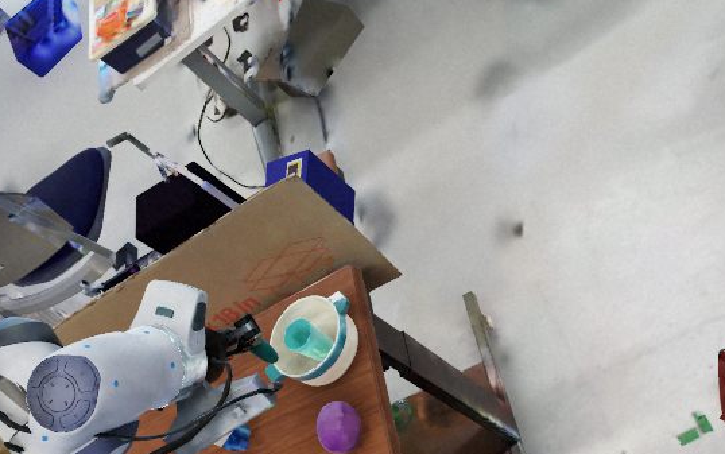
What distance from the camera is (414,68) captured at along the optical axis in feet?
8.180

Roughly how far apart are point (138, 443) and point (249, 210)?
17.90 inches

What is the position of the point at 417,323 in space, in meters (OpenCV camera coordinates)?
(0.147, 0.260, 2.011)

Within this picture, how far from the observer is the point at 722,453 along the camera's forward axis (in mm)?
1445

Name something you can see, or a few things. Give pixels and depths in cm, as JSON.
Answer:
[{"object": "teal cup", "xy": [298, 329], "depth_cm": 111.0}, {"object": "purple ball", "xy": [336, 427], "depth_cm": 98.7}]

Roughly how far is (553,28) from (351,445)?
1.612 m

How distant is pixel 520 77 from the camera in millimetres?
2217

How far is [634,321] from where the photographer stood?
1.678m

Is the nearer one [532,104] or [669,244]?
[669,244]

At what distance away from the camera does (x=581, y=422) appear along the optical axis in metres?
1.634

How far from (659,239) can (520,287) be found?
1.147 ft

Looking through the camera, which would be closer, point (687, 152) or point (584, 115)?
point (687, 152)

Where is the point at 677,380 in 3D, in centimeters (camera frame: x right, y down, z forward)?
(66.8, 32.5, 156.2)

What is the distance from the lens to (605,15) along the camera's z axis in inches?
84.56

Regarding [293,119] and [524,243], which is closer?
[524,243]

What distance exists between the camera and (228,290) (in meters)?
1.250

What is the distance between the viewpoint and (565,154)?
200.1 cm

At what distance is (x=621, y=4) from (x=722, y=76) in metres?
0.408
